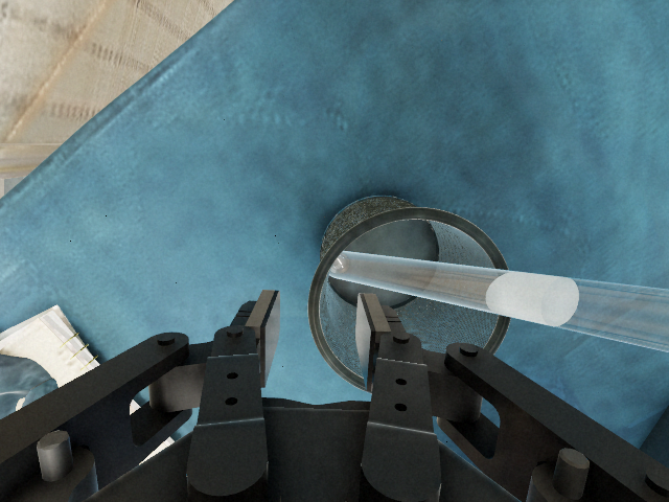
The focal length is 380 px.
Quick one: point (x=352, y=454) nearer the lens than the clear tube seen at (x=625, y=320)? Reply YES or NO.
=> YES
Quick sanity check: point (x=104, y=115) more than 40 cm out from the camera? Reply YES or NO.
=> NO
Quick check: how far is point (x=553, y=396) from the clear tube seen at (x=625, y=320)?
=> 4.8 cm
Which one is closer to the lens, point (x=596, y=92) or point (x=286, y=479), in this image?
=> point (x=286, y=479)
